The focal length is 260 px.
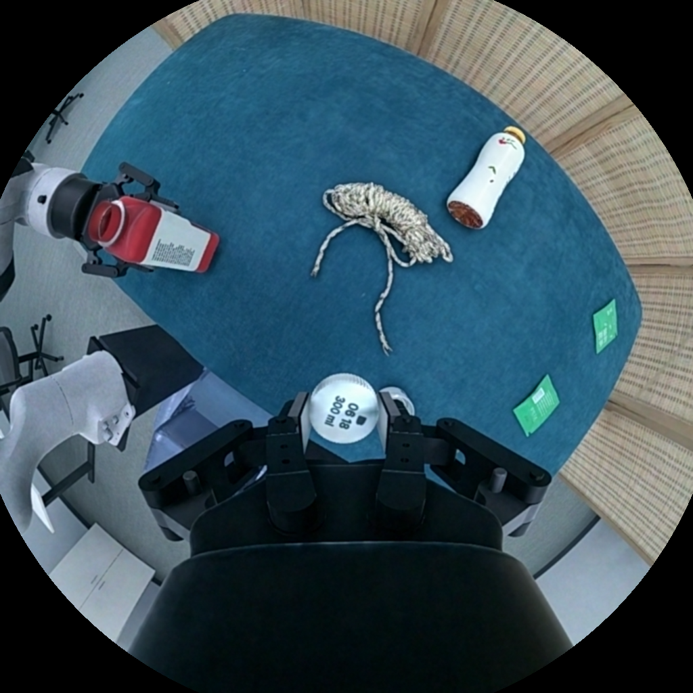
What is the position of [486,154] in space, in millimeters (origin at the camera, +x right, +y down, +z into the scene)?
(203, -277, 263)

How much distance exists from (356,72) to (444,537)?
0.577 metres

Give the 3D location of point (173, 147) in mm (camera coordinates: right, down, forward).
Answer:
(-313, -361, 296)

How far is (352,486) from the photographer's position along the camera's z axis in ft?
0.226

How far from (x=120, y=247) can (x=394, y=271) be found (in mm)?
327

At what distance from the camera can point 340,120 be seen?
0.977 ft

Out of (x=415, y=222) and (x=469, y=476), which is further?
(x=415, y=222)

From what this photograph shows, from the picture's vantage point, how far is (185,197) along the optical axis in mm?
318

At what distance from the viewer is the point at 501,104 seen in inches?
16.31

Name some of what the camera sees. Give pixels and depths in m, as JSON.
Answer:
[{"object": "red bottle", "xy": [122, 235], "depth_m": 0.151}, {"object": "coiled rope", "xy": [423, 237], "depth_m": 0.298}, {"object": "white bottle", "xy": [480, 188], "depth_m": 0.264}]

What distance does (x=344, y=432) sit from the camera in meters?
0.145

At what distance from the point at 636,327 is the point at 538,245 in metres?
0.431

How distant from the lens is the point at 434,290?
35.0 cm

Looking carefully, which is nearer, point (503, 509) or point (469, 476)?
point (503, 509)

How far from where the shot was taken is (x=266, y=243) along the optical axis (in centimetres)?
33.7

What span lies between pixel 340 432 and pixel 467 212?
0.331 m

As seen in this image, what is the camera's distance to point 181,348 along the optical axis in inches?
22.42

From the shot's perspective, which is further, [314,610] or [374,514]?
[374,514]
